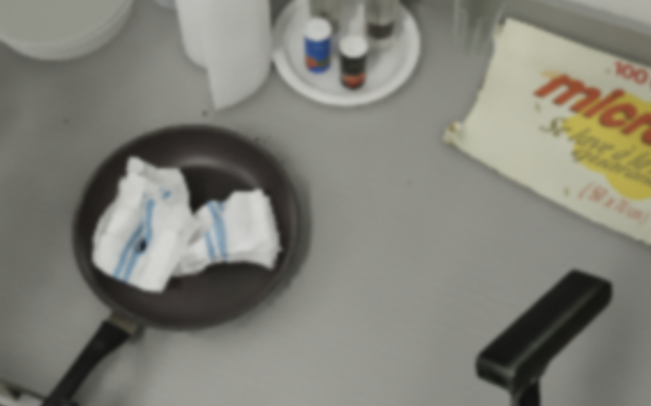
**From where this photo was taken, how far away is the spot at (x=446, y=367)? Answer in a sentence.**
Its depth is about 4.8 ft.

**Say whether the spot at (x=107, y=146) is located less than 10 ft from the camera that shot this.**
Yes

**Given 3.2 ft, is the yellow packaging seen at (x=612, y=148) nearer the camera than that?**
No

**How far away from the viewer does the spot at (x=629, y=342) sit? Tell me briefly.**
Estimated at 4.8 ft.

